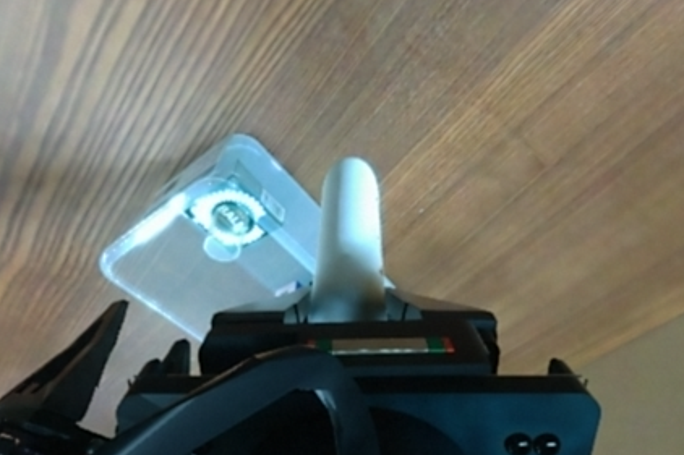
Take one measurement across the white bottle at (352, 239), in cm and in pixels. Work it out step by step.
True size ≈ 2.6 cm
Endpoints: (318, 239), (380, 239)
Apparent size = 380 − 318 = 62 px
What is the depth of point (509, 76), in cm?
33.6
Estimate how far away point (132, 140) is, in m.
0.369
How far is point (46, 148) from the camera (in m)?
0.373
